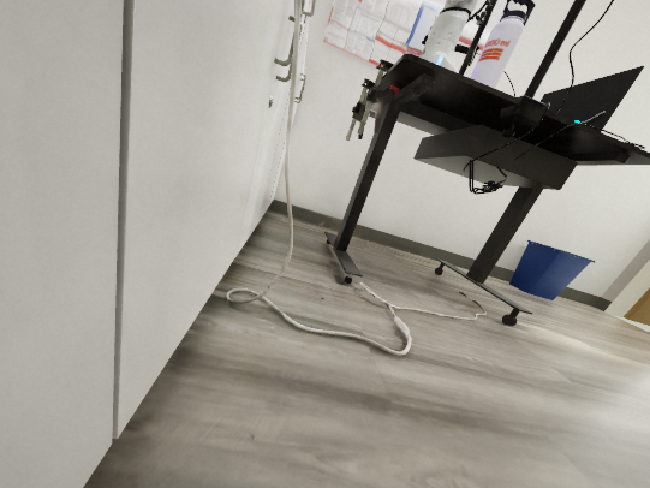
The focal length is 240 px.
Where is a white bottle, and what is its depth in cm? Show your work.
Position in the image: (496, 51)
Opposite edges: (485, 43), (511, 56)
Span in the image = sqrt((511 - 485)^2 + (56 - 43)^2) = 29 px
Real span: about 9.2 cm
Depth = focal length * real span / span in the image = 240 * 9.2 / 29 = 76.1 cm
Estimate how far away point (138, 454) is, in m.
0.286
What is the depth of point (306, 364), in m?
0.501
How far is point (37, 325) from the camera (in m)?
0.100
